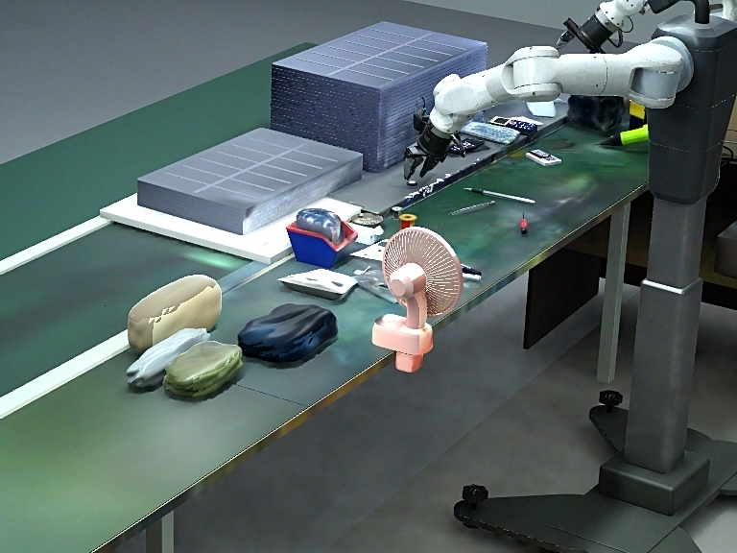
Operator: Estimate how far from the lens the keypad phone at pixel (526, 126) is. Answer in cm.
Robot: roughly 532cm
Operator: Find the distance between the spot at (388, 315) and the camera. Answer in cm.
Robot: roughly 414cm
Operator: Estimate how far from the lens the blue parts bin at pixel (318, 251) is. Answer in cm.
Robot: roughly 448cm
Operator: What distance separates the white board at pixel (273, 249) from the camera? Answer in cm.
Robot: roughly 450cm
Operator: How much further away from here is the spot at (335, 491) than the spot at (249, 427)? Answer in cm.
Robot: roughly 145cm
